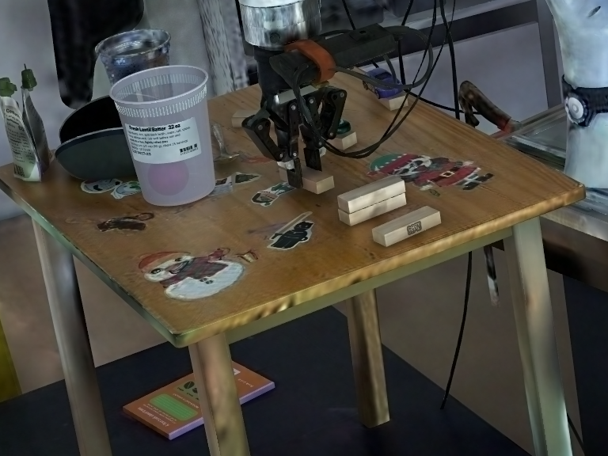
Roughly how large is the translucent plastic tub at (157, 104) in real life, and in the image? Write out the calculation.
Real span ≈ 17.0 cm
Edge pixels: (157, 67), (167, 205)
Span in pixels = sqrt((167 - 157)^2 + (205 - 67)^2) = 138 px
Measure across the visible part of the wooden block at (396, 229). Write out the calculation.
Real span ≈ 8.0 cm
Edge pixels: (373, 240), (439, 212)
Span in pixels = sqrt((439 - 373)^2 + (240 - 212)^2) = 72 px
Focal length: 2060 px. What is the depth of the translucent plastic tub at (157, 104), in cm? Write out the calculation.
Distance = focal length * real span / span in pixels = 2060 * 17.0 / 138 = 253.8 cm
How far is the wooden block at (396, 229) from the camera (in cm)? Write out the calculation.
Distance = focal length * real span / span in pixels = 2060 * 8.0 / 72 = 228.9 cm
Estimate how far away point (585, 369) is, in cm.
300.9
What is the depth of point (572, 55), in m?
2.77
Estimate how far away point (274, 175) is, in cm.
246.9
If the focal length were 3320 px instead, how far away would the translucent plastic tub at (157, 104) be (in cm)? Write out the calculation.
Distance = focal length * real span / span in pixels = 3320 * 17.0 / 138 = 409.0 cm
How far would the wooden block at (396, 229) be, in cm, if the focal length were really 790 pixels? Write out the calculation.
Distance = focal length * real span / span in pixels = 790 * 8.0 / 72 = 87.8 cm
